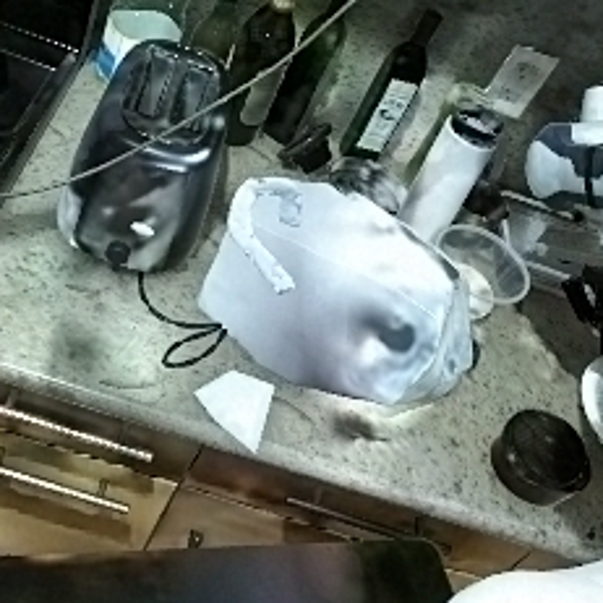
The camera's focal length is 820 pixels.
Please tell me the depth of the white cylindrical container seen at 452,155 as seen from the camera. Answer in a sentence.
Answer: The white cylindrical container seen at 452,155 has a depth from the camera of 107.4 centimetres.
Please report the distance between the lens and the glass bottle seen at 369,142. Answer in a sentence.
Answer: The photo places the glass bottle seen at 369,142 at a depth of 125.4 centimetres.
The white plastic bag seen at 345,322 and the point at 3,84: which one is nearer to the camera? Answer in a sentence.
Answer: Comparing the white plastic bag seen at 345,322 and the point at 3,84, the smaller distance from the camera belongs to the white plastic bag seen at 345,322.
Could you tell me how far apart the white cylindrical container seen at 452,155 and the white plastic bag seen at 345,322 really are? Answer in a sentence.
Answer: From the white cylindrical container seen at 452,155 to the white plastic bag seen at 345,322 it is 31.2 centimetres.
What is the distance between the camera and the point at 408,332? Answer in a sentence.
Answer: The point at 408,332 is at a depth of 87.2 centimetres.
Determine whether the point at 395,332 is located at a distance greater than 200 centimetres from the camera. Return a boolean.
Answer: false
